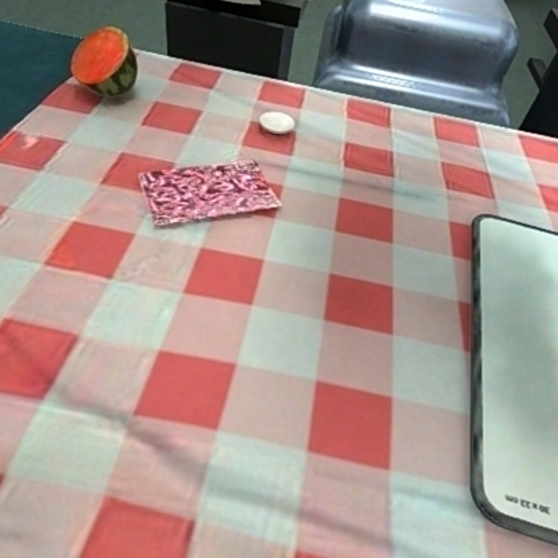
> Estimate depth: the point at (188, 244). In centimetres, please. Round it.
30 centimeters
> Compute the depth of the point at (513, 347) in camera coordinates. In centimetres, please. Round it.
27 centimeters
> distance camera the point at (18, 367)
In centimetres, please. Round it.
22 centimeters
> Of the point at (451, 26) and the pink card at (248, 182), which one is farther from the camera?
the point at (451, 26)
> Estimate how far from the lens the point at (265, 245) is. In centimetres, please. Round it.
31 centimeters
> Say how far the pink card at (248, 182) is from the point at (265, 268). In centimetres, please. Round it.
9 centimeters
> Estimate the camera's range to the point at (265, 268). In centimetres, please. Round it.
29 centimeters
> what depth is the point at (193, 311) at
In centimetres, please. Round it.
26 centimeters
